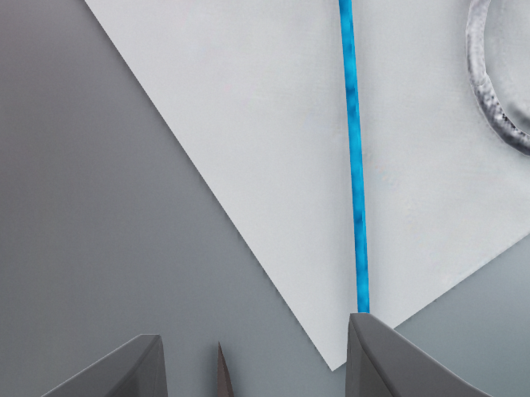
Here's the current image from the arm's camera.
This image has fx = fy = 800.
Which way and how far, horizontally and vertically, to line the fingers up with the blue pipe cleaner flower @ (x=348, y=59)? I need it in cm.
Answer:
right by 1.7 cm, up by 1.6 cm
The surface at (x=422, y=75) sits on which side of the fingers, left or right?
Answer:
right
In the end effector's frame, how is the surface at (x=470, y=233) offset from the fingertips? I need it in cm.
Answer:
right by 4.6 cm, down by 2.2 cm, forward by 8.2 cm
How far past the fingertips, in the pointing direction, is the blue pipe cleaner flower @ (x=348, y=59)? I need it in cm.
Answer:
9.0 cm
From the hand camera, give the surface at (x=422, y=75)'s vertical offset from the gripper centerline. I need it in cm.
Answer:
up by 1.0 cm
